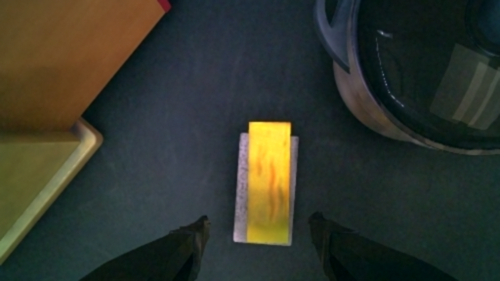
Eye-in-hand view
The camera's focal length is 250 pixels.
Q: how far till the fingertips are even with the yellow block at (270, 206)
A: 0.9cm
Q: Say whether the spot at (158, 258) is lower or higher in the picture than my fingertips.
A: Lower
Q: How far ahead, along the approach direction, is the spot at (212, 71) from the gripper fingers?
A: 6.5cm
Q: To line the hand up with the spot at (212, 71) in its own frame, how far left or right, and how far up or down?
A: Left by 3.3cm, up by 7.9cm
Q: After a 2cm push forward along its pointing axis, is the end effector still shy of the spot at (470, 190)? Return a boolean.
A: True
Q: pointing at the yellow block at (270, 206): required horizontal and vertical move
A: Right by 0.7cm, up by 0.4cm
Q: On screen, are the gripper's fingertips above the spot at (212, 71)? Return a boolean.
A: False
